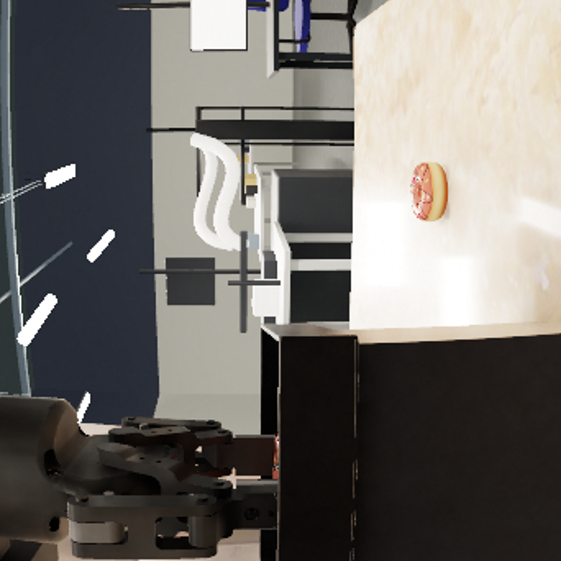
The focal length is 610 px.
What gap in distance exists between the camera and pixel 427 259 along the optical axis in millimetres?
594

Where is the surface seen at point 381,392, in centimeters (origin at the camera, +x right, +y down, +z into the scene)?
(3.8, 4.2, 22.2)

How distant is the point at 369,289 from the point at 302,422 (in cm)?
65.2

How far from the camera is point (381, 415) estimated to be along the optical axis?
22.2cm

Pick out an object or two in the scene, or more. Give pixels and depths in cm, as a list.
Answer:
- black box lid (310,435): 21.6 cm

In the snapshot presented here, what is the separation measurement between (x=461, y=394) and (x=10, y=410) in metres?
0.201

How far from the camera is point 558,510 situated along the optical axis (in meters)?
0.226

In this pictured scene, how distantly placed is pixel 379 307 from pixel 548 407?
1.873 ft

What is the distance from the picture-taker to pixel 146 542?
222mm

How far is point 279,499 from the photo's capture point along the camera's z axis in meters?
0.214

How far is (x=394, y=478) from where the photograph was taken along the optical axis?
22.1 centimetres

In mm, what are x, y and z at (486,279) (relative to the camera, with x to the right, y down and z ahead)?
(158, 1, 448)

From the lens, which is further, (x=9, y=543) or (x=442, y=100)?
(x=442, y=100)

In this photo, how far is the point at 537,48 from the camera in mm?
341

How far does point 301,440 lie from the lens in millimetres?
216

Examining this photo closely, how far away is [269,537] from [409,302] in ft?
1.181
